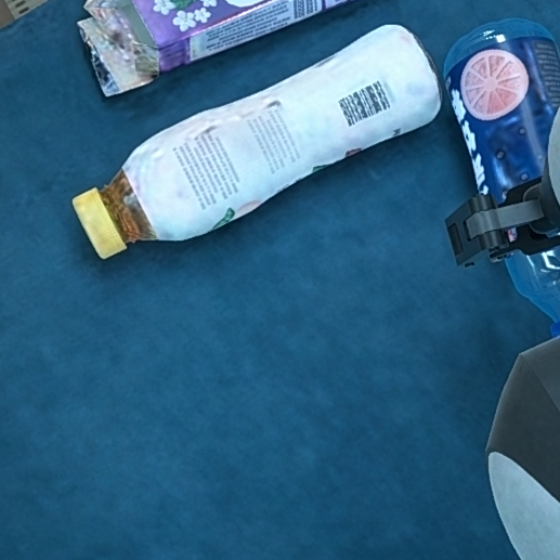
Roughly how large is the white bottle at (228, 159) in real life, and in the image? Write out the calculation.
Real size ≈ 20.4 cm
Endpoints: (111, 218), (430, 59)
Apparent size = √((430 − 111)² + (218 − 59)²) = 356 px
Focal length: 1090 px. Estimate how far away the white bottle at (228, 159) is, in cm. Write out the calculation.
Depth = focal length × real size ÷ apparent size = 1090 × 20.4 ÷ 356 = 62.5 cm
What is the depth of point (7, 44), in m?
0.706
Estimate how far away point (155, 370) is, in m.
0.631
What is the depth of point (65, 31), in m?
0.710
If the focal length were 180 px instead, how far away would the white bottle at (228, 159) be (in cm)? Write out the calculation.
Depth = focal length × real size ÷ apparent size = 180 × 20.4 ÷ 356 = 10.3 cm
